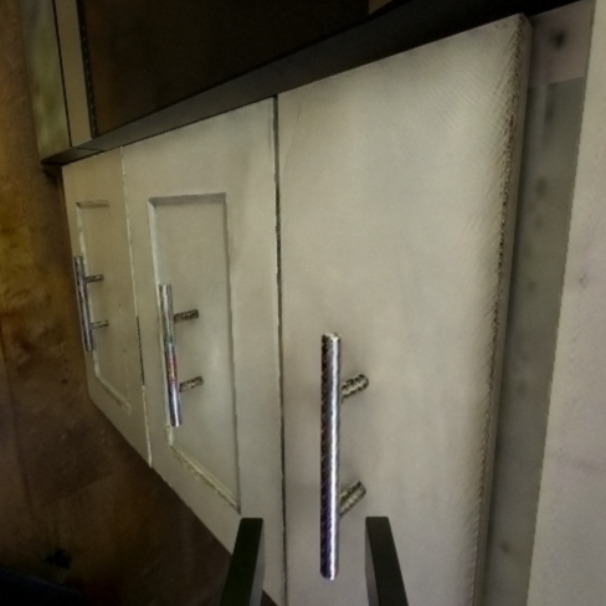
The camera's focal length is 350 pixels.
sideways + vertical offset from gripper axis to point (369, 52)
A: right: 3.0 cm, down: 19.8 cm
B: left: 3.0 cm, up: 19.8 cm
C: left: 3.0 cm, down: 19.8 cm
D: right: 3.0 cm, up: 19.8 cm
D: right: 3.0 cm, up: 19.8 cm
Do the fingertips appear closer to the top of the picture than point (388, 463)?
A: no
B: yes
A: no
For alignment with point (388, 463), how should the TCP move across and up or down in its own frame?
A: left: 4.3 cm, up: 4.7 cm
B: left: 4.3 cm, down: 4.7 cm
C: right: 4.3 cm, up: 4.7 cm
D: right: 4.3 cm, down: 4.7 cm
D: right: 4.3 cm, down: 4.7 cm
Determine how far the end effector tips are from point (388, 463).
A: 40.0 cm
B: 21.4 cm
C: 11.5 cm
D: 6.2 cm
C: 11.5 cm
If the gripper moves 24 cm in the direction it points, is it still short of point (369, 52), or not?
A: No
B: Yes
A: No
